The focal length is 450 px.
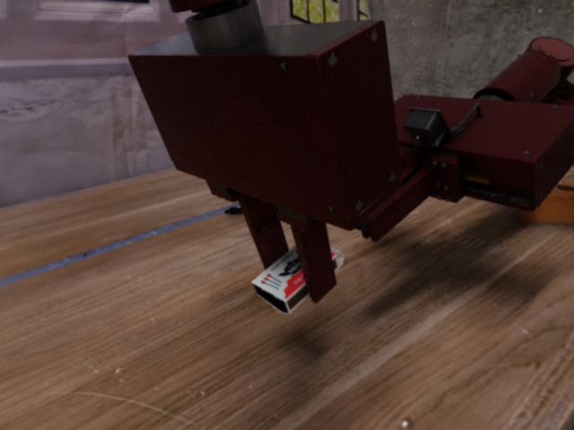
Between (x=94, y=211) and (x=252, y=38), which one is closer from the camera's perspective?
(x=252, y=38)

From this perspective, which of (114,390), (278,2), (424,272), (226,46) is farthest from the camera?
(278,2)

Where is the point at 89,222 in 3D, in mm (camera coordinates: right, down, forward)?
(-282, 11, 627)

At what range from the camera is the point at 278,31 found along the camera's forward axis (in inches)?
8.59

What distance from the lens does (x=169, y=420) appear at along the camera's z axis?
0.960 feet

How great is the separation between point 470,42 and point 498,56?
0.078 meters

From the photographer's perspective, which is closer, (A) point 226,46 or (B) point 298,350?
(A) point 226,46

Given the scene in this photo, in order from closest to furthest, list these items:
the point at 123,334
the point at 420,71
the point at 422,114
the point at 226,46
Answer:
1. the point at 226,46
2. the point at 422,114
3. the point at 123,334
4. the point at 420,71

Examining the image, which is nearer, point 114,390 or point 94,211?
point 114,390

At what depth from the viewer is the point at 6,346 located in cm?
37.1

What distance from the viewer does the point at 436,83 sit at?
1169mm

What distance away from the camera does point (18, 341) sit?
376 mm

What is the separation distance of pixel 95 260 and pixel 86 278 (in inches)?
1.69

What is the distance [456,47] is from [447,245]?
772 mm

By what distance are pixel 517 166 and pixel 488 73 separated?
33.89 inches

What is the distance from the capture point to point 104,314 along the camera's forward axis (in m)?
0.410

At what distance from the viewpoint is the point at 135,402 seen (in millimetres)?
308

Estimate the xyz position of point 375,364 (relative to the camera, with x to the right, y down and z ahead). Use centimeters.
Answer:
(6.6, 11.2, 33.8)

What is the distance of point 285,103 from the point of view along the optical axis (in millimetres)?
192

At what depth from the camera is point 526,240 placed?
20.63 inches

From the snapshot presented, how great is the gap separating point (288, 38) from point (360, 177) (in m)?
0.070

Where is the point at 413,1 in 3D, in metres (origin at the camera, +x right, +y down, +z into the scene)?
(0.323, -0.549, 1.157)

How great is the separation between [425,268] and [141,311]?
0.289 meters
